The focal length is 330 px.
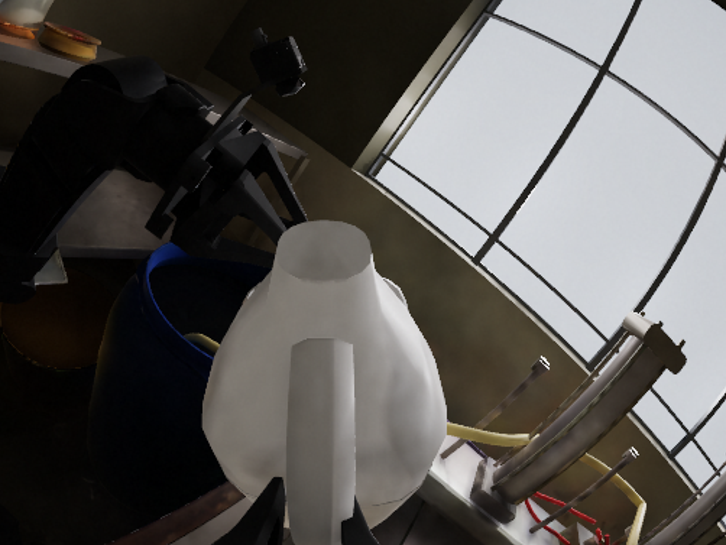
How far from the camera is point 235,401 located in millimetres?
110

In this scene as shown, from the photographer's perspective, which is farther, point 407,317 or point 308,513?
point 407,317

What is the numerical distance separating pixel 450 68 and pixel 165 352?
125.2 cm

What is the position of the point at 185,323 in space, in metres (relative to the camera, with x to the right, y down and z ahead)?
(-0.417, 0.125, 0.709)

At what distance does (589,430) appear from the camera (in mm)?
370

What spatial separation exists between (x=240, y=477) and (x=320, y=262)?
3.89 inches

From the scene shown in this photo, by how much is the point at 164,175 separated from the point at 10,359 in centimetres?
131.5

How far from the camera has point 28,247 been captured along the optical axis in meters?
0.198

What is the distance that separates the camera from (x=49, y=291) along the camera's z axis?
936 mm

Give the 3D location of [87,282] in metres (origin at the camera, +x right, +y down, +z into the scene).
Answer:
(-1.227, 0.064, 1.137)

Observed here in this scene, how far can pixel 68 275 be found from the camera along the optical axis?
1.079 meters

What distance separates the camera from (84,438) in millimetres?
865

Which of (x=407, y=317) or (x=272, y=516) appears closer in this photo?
(x=272, y=516)

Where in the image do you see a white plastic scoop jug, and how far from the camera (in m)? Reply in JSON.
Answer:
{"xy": [315, 406], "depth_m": 0.085}

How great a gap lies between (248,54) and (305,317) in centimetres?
174.3

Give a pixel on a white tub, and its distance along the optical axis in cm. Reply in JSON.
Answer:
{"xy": [36, 25], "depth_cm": 30.0}

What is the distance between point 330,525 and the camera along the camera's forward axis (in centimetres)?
7.4

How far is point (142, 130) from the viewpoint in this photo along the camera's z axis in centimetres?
15.8

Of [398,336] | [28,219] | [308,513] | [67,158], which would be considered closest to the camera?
[308,513]
